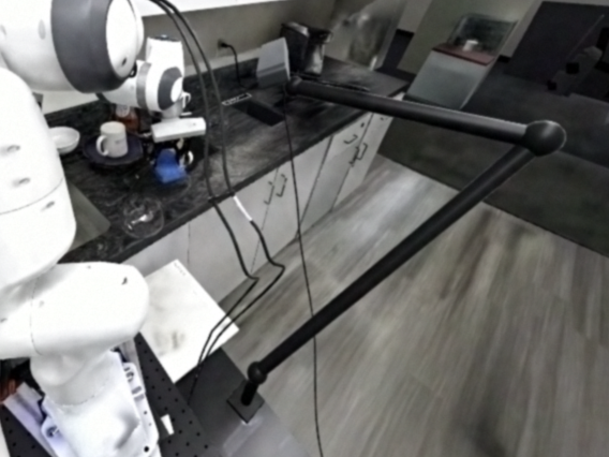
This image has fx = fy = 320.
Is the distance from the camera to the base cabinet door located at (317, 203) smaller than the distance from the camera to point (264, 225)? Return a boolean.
False
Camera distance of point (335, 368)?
Approximately 1.66 m
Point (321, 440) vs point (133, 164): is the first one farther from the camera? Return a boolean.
True
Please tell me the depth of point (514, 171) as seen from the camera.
Approximately 0.48 m
